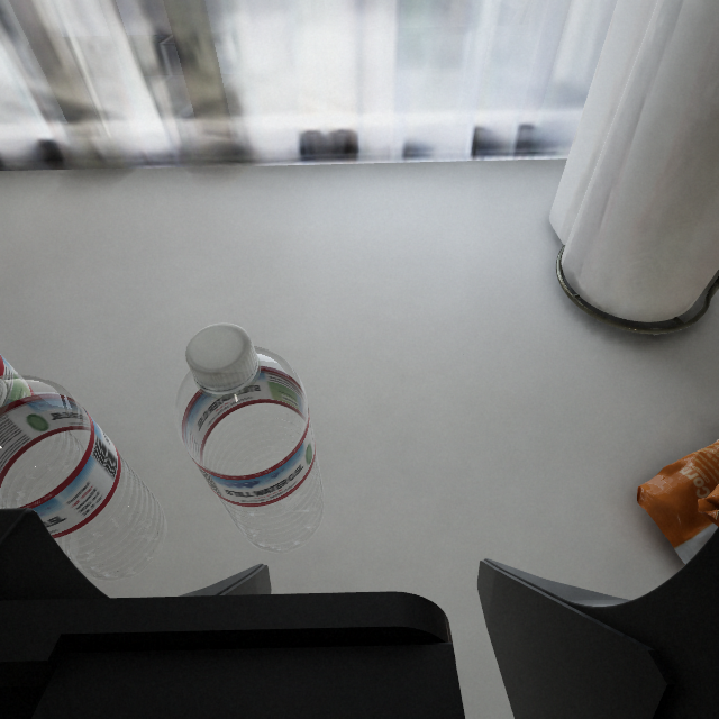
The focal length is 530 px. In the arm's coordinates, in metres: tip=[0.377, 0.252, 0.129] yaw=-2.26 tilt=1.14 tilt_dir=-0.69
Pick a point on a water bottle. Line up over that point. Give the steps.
Water bottle: at (261, 490)
Spot straight below the gripper: (372, 664)
Offset right in the picture ≈ -0.054 m
Offset up in the picture ≈ 0.064 m
Picture right, in the arm's axes = (cos(yaw), sin(yaw)) = (cos(-2.26), sin(-2.26)) = (-0.636, -0.772)
Picture up, in the arm's axes = (-sin(yaw), cos(yaw)) = (0.772, -0.636)
Move = offset right · picture right + offset up · picture up = -0.054 · (-0.636, -0.772) + 0.064 · (0.772, -0.636) = (0.084, 0.001) m
Target = tip + move = (0.377, 0.252) + (0.084, 0.001) = (0.461, 0.253) m
Length of the move = √(0.084² + 0.001²) = 0.084 m
Lined up already (within 0.02 m)? 0.084 ≥ 0.02, so no
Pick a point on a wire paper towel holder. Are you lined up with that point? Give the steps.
Wire paper towel holder: at (584, 308)
Spot straight below the gripper: (372, 664)
Offset right in the picture ≈ 0.198 m
Offset up in the picture ≈ 0.271 m
Picture right, in the arm's axes = (cos(yaw), sin(yaw)) = (cos(-2.26), sin(-2.26)) = (-0.636, -0.772)
Picture up, in the arm's axes = (-sin(yaw), cos(yaw)) = (0.772, -0.636)
Move = offset right · picture right + offset up · picture up = 0.198 · (-0.636, -0.772) + 0.271 · (0.772, -0.636) = (0.083, -0.325) m
Target = tip + move = (0.377, 0.252) + (0.083, -0.325) = (0.460, -0.073) m
Length of the move = √(0.083² + (-0.325)²) = 0.335 m
Lined up (within 0.02 m)? 0.335 ≥ 0.02, so no
